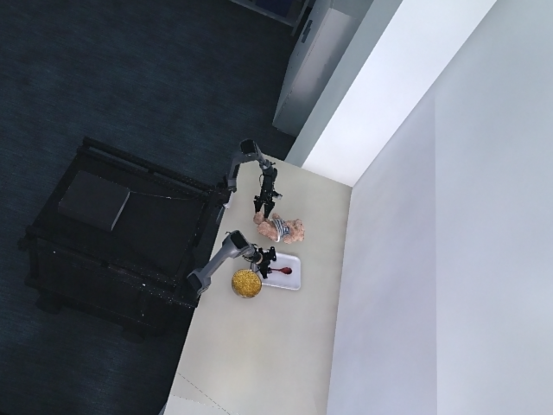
Query: Report the point-to-point distance between the spot at pixel <168, 311> and the spot at pixel <379, 115>.
a: 1.59 metres
b: 2.71 metres
Result: a
Query: Roughly how far is the spot at pixel <352, 204> from the spot at pixel <428, 37> in the actual scene?
a: 1.08 metres
b: 0.55 metres
c: 2.09 metres
d: 0.28 metres
Result: a
Query: what depth is the dark grey box at <93, 199> at
a: 1.39 metres
b: 0.75 metres
c: 2.57 metres
Result: c
Query: Compare the depth of the spot at pixel <428, 37> and the teddy bear at <287, 232>; which is closer to the camera?
a: the teddy bear at <287, 232>
b: the spot at pixel <428, 37>
Result: b
